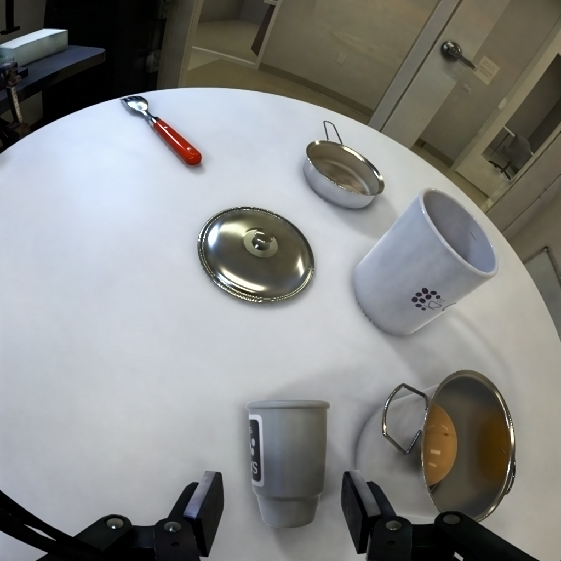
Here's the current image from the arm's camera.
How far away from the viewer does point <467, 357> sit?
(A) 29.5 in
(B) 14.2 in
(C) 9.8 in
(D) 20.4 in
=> C
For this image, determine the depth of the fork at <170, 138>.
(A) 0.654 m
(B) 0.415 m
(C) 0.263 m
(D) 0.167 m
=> C
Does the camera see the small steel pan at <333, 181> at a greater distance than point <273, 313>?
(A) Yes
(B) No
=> A
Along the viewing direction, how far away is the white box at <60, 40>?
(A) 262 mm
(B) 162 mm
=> A
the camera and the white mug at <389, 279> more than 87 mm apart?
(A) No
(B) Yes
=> B
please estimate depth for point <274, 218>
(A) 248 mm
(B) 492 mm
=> A
